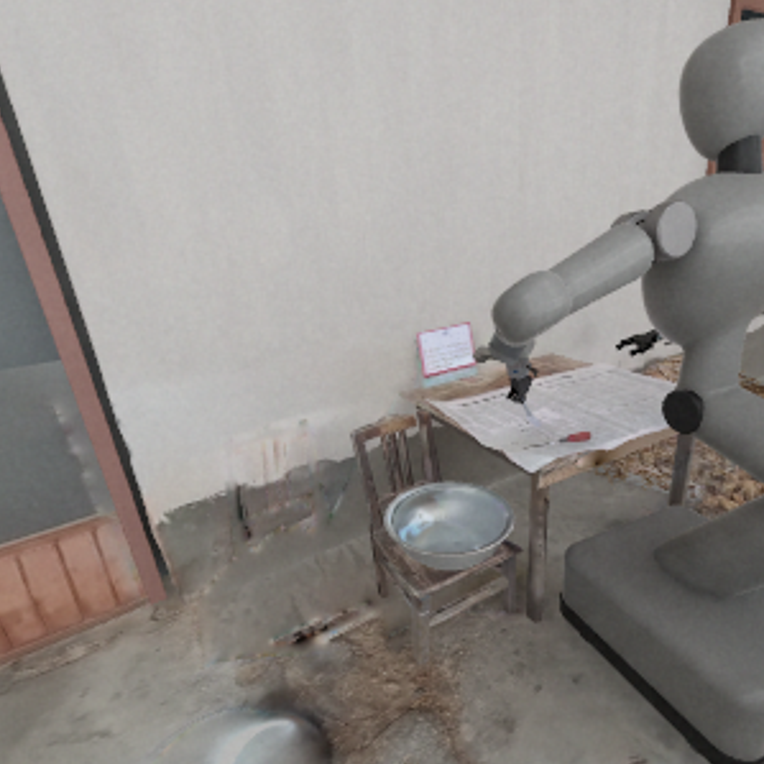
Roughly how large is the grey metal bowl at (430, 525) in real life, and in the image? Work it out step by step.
Real span ≈ 35.2 cm
Edge pixels: (386, 526), (513, 526)
Span in the image = 513 - 386 = 127 px
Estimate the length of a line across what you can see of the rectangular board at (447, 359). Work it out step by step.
Real span ≈ 20.6 cm
Edge pixels: (441, 327), (451, 380)
Span in the image = sqrt((451 - 441)^2 + (380 - 327)^2) = 54 px
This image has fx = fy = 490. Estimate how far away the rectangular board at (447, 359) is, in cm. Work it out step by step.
Distance from the camera = focal length * real span / span in the image = 490 * 20.6 / 54 = 186.9 cm
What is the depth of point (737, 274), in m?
0.885
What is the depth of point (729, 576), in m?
1.092
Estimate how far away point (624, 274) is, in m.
0.829
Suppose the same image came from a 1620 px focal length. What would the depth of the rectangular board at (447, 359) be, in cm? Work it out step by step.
Distance from the camera = focal length * real span / span in the image = 1620 * 20.6 / 54 = 618.0 cm
